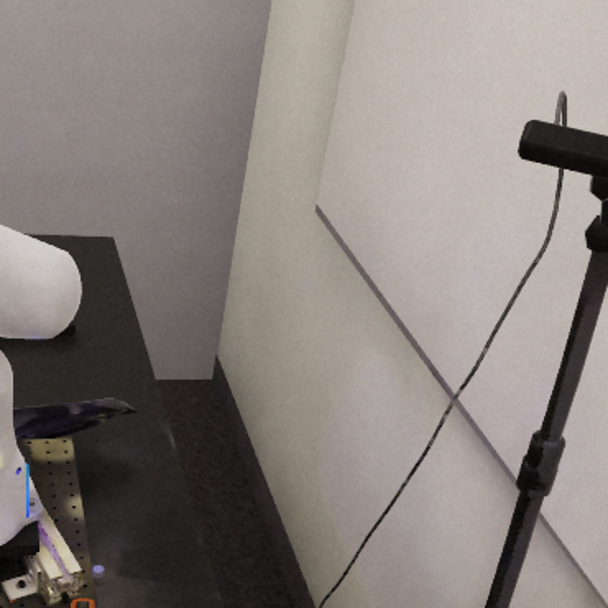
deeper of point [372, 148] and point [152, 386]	point [372, 148]
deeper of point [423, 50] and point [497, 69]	point [423, 50]
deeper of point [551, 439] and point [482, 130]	point [482, 130]
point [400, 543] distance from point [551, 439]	71 cm
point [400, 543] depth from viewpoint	172 cm
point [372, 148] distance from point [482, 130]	43 cm
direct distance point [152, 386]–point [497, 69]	74 cm
